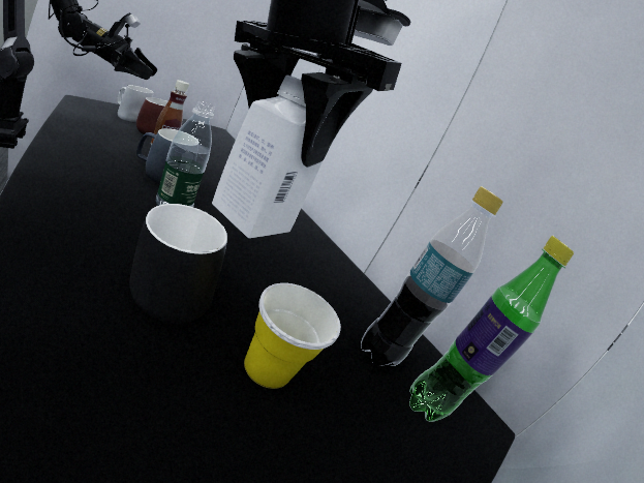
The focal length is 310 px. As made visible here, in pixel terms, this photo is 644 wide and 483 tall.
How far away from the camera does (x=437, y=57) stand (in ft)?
1.52

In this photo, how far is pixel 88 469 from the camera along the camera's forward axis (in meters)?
0.12

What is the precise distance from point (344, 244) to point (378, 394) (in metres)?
0.34

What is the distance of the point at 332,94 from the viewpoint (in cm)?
16.6

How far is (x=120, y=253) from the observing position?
0.31 m

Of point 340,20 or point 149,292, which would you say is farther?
point 149,292

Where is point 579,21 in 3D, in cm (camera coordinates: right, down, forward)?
(40.3, -32.4, 26.4)

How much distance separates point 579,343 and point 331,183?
55.2 centimetres

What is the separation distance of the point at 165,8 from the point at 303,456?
1107mm

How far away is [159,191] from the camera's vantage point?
1.325ft

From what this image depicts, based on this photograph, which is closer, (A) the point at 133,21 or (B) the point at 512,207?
(B) the point at 512,207

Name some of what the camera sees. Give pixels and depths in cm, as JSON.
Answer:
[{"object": "white container", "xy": [267, 164], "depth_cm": 21.4}, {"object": "yellow cup", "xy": [306, 315], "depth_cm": 29.0}, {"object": "water bottle", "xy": [174, 178], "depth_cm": 38.7}, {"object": "black cup", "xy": [171, 234], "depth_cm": 31.1}, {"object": "dark cola bottle", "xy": [393, 332], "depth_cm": 34.0}, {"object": "green soda bottle", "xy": [462, 369], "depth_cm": 27.4}]

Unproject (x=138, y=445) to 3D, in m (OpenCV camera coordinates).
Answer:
(-0.130, 0.151, 0.161)

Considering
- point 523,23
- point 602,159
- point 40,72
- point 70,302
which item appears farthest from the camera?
point 40,72

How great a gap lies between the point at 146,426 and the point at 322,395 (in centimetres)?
17.3

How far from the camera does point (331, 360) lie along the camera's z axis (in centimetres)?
34.0

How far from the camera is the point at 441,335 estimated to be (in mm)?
452

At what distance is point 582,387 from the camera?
0.26m
